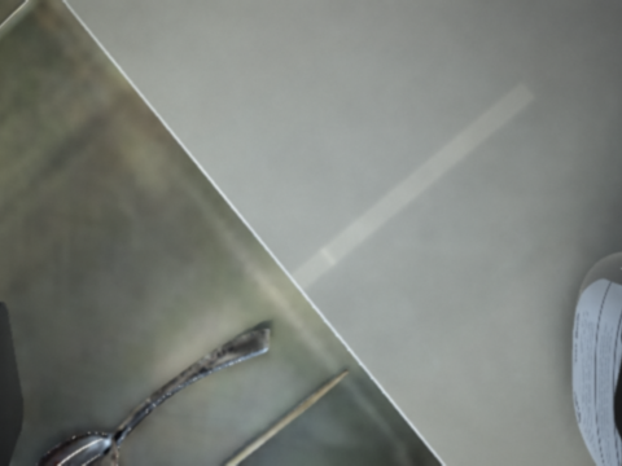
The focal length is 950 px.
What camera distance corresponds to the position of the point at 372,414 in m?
0.580

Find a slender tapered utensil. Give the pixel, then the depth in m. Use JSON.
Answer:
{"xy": [236, 461], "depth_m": 0.589}

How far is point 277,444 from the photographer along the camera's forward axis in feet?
1.937

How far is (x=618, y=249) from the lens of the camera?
15.54 inches

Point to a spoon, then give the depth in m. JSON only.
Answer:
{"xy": [109, 451], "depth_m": 0.607}

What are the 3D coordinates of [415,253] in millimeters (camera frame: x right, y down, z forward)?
(45, 9, 407)

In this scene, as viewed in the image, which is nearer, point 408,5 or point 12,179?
point 408,5

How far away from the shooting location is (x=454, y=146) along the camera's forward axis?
0.404m

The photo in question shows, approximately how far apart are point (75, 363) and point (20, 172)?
12.9cm

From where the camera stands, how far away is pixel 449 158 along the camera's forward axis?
404 mm

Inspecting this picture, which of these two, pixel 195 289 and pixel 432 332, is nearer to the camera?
pixel 432 332

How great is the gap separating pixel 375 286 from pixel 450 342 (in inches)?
1.56

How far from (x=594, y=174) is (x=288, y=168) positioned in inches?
5.06

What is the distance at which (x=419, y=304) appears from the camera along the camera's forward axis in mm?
408

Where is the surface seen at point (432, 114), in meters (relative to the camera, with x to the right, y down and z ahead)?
(0.052, -0.050, 0.405)

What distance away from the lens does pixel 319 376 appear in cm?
58.4

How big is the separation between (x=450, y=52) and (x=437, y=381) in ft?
0.460

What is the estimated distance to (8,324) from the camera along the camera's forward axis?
12.9 cm

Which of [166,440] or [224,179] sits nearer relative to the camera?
[224,179]
